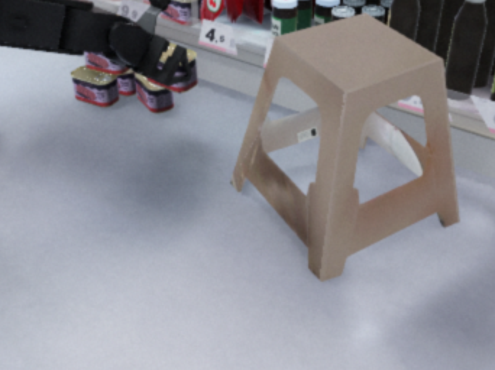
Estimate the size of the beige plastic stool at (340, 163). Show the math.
Real size ≈ 34.0 cm
Endpoints: (327, 23), (350, 255)
Size in the image = √((350 - 327)² + (255 - 23)²) = 233 px
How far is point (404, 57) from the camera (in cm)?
86.6
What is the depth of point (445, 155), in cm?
92.6
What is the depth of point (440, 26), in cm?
112.7
